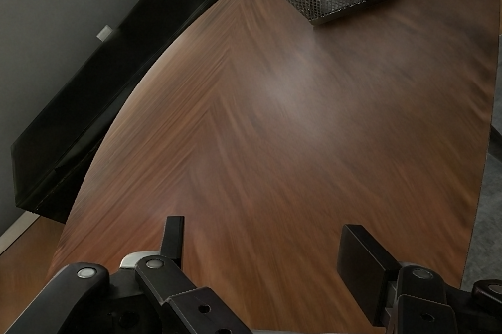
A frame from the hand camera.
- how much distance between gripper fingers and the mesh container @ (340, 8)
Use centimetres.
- 21.8 centimeters
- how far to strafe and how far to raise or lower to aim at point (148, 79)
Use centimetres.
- Left: 8.1 centimeters / up: 4.8 centimeters
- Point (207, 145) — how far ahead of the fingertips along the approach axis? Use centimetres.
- 19.3 centimeters
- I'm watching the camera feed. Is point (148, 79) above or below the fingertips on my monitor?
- Above
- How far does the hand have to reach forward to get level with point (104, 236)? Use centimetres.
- 21.3 centimeters
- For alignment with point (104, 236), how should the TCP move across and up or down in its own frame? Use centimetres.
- Left: 11.7 centimeters / down: 9.7 centimeters
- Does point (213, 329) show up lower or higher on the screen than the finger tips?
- Lower
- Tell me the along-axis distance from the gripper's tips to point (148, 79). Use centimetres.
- 32.9 centimeters
